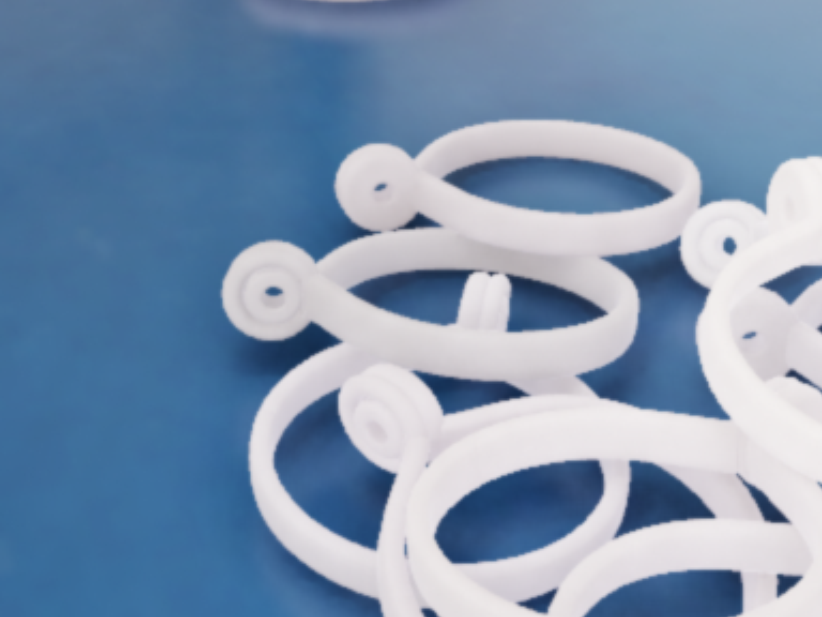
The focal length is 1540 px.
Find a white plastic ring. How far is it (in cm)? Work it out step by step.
Location: (457, 354)
Edge pixels: (235, 260), (633, 339)
Size in pixels = √((633 - 235)² + (339 - 260)²) = 406 px
Physical size ≈ 5.2 cm
Distance from the camera = focal length × physical size / size in pixels = 1540 × 5.2 / 406 = 19.7 cm
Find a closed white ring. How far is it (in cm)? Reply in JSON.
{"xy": [797, 228], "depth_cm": 18.2}
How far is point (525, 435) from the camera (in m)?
0.174
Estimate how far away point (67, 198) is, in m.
0.246
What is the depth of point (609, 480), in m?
0.180
